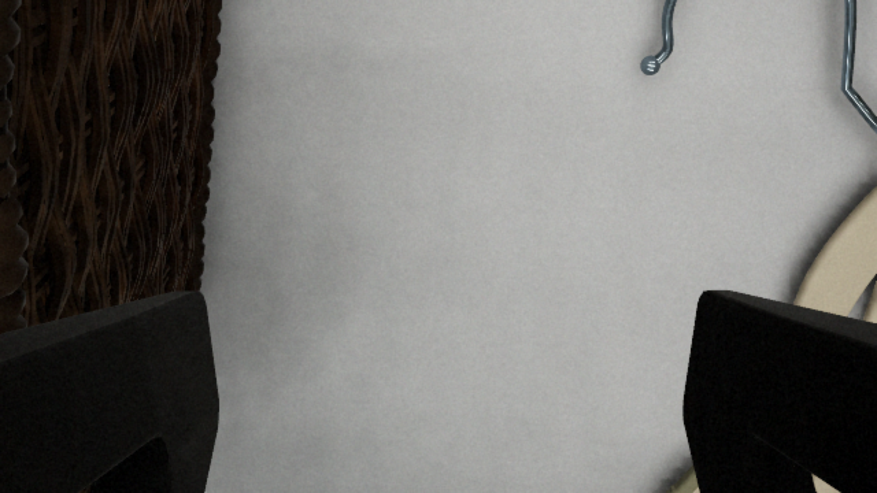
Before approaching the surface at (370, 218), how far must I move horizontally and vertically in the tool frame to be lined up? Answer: left by 0.8 inches, down by 2.0 inches
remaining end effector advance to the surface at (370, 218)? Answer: 6.0 inches
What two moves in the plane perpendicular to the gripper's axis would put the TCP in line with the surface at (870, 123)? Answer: right by 4.4 inches, down by 0.8 inches
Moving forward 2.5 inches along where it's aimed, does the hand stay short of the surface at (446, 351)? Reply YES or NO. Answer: YES
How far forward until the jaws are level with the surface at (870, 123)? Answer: 5.7 inches
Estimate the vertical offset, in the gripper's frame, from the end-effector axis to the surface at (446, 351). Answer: down by 3.8 inches
